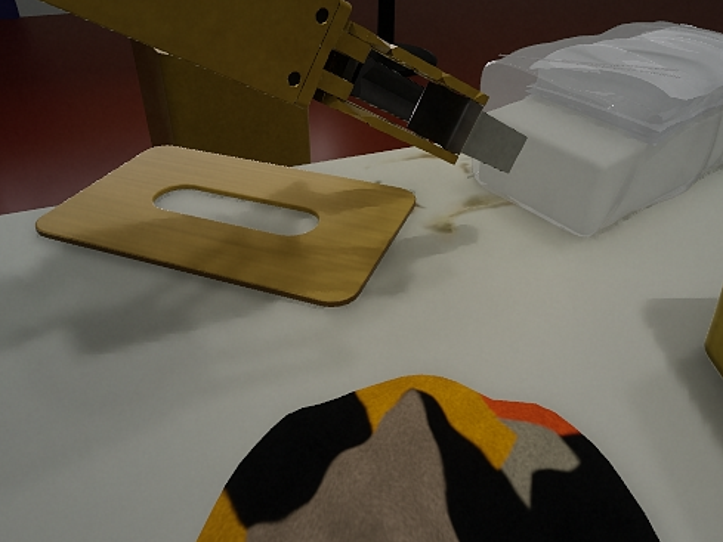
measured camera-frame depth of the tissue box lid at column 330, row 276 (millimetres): 341
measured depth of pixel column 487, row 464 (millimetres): 246
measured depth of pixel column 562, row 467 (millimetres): 241
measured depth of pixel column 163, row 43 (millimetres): 184
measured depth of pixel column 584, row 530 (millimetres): 220
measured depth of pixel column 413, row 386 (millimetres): 277
